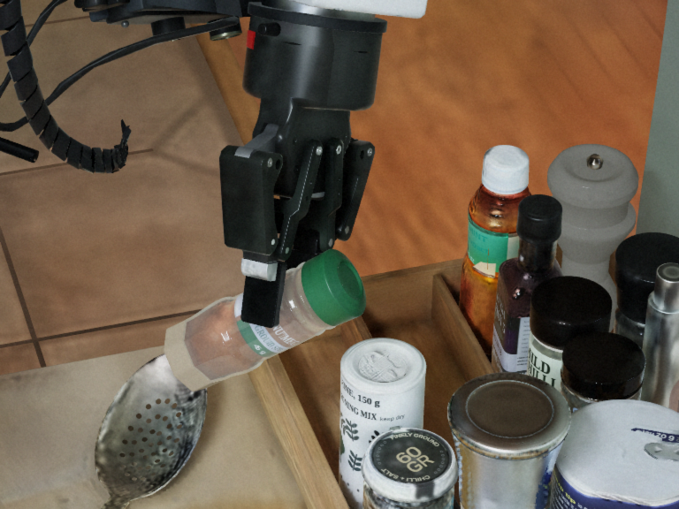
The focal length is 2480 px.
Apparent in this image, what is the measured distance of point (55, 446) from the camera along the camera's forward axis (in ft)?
5.149

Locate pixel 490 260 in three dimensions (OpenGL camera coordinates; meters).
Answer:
(0.097, -0.004, -1.589)

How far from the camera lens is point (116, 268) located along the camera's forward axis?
3.221 meters

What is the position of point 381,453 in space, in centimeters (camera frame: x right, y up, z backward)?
(2.4, -11.5, -142.7)

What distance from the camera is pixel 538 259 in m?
1.524

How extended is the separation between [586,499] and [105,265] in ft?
6.396

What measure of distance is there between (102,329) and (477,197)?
62.61 inches

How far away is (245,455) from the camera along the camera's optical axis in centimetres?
156.5

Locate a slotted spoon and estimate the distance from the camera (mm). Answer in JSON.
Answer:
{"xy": [108, 439], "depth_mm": 1556}

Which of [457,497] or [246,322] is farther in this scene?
[457,497]

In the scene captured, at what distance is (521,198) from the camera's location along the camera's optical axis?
157.3 centimetres

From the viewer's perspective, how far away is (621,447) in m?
1.352

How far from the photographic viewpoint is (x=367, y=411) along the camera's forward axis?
1.445 meters

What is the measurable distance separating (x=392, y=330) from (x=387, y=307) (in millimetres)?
17

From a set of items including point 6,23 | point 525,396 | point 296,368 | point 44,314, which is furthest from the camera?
point 44,314

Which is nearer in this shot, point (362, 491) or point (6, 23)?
point (6, 23)

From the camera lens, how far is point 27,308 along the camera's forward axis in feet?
10.338

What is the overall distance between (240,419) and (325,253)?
0.830 feet

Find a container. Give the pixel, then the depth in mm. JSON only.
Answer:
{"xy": [215, 340], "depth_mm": 1390}
